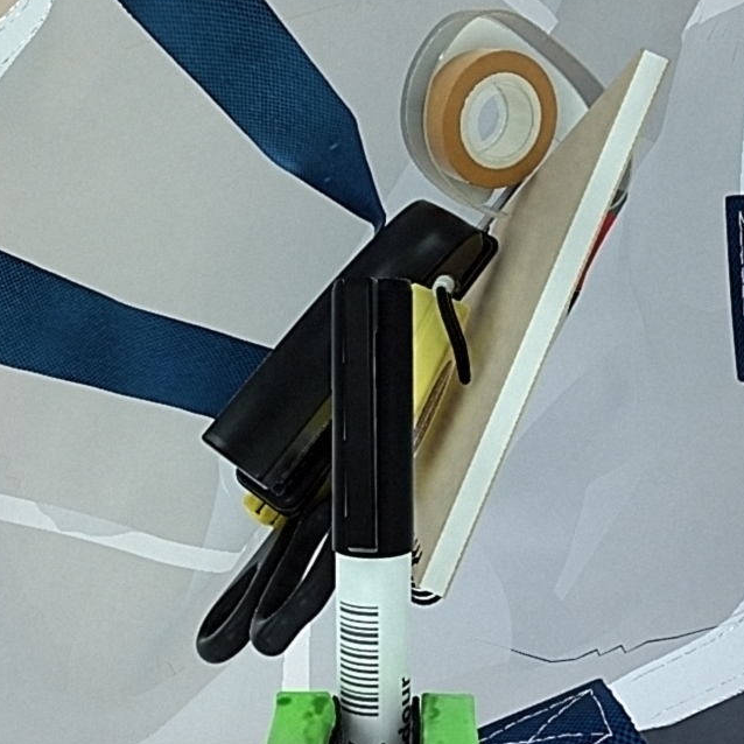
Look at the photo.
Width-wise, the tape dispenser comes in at 0.06 m.
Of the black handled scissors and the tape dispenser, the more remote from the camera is the tape dispenser.
